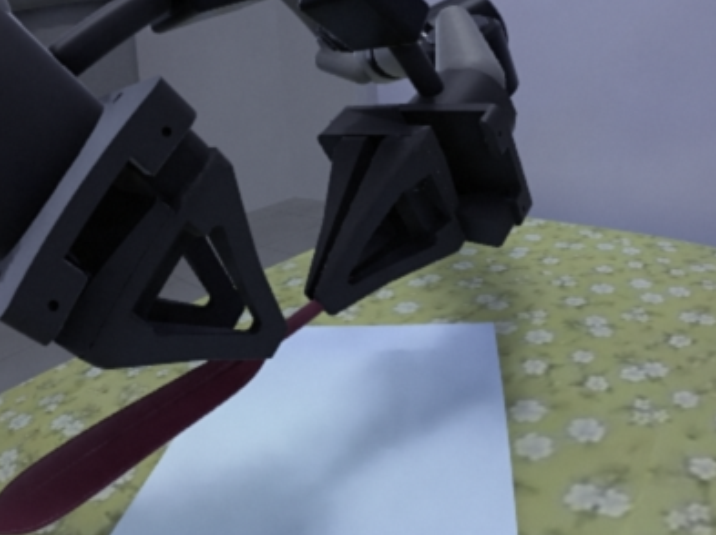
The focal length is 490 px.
Input: Work out how far pixel (x=390, y=197) is from the camera's viewpoint.
[A] 32.2 centimeters
[B] 50.9 centimeters
[C] 20.4 centimeters
Output: [C]
Input: Please tell me the depth of the maroon feather quill pen at (x=214, y=383) as seen from the camera.
[A] 8.0 centimeters
[B] 17.5 centimeters
Output: [B]
Input: Give the depth of pixel (x=10, y=126) relative to the camera.
[A] 9.2 centimeters
[B] 19.9 centimeters
Output: [A]
Input: What distance separates pixel (x=492, y=384) from the camera?
[A] 30.7 centimeters
[B] 52.5 centimeters
Output: [A]
Input: what depth is pixel (x=487, y=444) at
[A] 18.2 centimeters
[B] 25.5 centimeters
Output: [B]
